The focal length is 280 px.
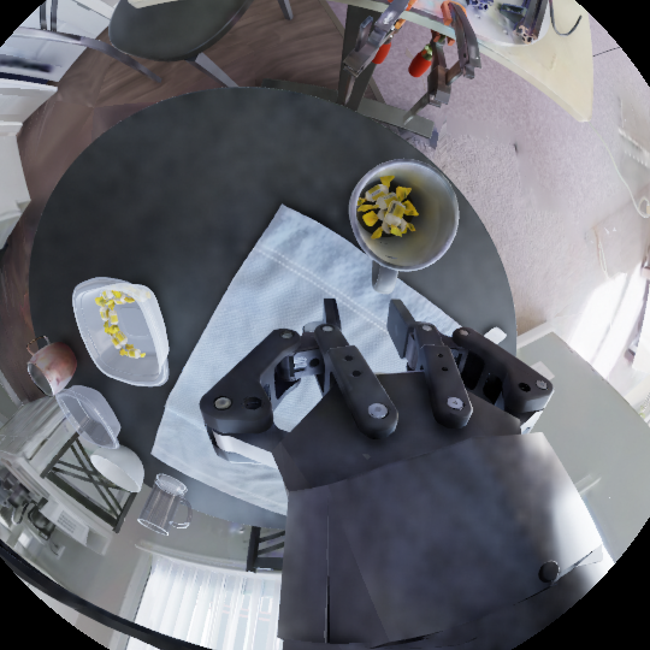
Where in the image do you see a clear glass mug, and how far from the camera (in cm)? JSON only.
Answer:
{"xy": [166, 494], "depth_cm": 54.7}

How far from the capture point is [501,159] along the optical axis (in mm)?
837

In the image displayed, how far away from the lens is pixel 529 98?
677mm

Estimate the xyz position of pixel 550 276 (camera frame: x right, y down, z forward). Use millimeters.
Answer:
(1148, -216, 1062)

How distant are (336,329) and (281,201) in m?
0.221

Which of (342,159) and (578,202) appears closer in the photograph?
(342,159)

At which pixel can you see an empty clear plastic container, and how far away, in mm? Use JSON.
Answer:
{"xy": [87, 412], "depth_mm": 496}

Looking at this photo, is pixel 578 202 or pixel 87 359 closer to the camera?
pixel 87 359

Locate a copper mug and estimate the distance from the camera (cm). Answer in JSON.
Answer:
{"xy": [53, 371], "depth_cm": 33.8}

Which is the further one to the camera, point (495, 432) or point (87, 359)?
point (87, 359)

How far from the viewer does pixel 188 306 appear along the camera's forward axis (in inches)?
13.83

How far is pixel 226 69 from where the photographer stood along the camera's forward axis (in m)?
0.691

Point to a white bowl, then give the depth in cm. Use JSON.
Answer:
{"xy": [126, 470], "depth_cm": 48.0}

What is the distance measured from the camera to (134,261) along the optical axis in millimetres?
320

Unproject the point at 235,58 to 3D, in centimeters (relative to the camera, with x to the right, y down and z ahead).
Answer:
(-33.6, -102.5, 66.9)

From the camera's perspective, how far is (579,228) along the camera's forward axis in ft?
3.064

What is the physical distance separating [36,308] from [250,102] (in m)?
0.602

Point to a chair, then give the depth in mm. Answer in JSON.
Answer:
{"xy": [171, 37], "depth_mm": 322}

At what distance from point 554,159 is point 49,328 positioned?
1.872 meters

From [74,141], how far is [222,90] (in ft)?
4.681

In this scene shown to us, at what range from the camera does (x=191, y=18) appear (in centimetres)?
29.8

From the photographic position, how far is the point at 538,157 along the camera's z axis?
2.645ft
